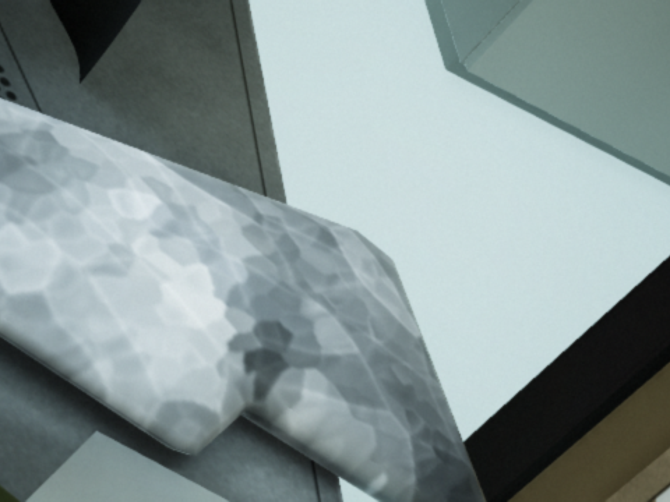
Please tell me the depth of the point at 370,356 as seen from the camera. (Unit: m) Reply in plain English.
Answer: By my estimate, the point at 370,356 is 0.635 metres from the camera.
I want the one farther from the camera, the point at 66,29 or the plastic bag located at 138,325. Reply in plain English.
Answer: Looking at the point at 66,29 and the plastic bag located at 138,325, the one further back is the point at 66,29.
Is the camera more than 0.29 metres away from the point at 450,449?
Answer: yes
